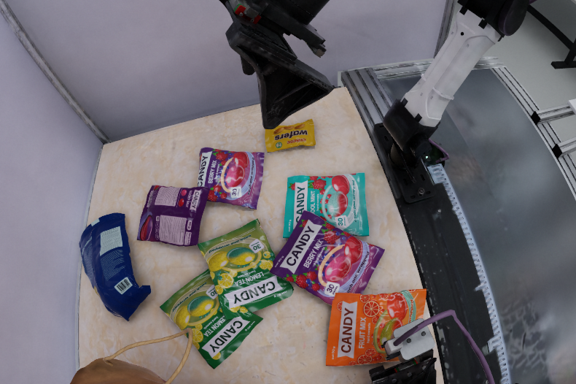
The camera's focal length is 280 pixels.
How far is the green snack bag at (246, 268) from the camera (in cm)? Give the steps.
True size: about 11.9 cm
Endpoints: (213, 283), (275, 256)
Apparent size = sqrt((275 - 213)^2 + (283 - 256)^2) = 68 px
Distance = focal length * true size / apparent size = 280 * 11.9 / 68 = 49.0 cm
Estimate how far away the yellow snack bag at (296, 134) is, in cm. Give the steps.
True size: about 11.1 cm
Endpoints: (264, 139), (314, 132)
Apparent size = sqrt((314 - 264)^2 + (139 - 132)^2) = 50 px
Distance = focal length * true size / apparent size = 280 * 11.1 / 50 = 62.2 cm
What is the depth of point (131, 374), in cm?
24.7
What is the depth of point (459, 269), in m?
0.408
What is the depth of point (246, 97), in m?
0.772
